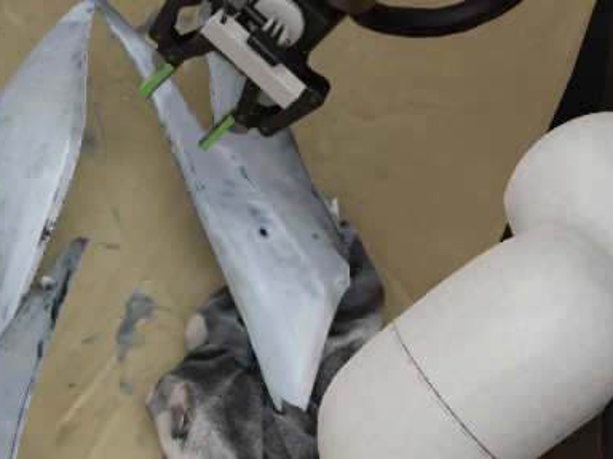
(1) What is the depth value of the spot at pixel (482,372)?
A) 1.6 feet
B) 4.7 feet
C) 2.3 feet
D) 3.3 feet
Solution: B
(2) Distance from camera: which is greater, the spot at pixel (388,329) or the spot at pixel (246,123)?
A) the spot at pixel (388,329)
B) the spot at pixel (246,123)
Solution: B
(3) depth from camera for the spot at pixel (276,195)
A) 15.2 feet
B) 7.1 feet
Solution: B
(4) Tell me if the spot at pixel (403,391) is farther away than the spot at pixel (300,23).
A) No
B) Yes
Solution: A
(5) From where this photo was taken, how far away is the spot at pixel (342,330)?
A) 6.9 feet
B) 3.4 feet
Solution: A
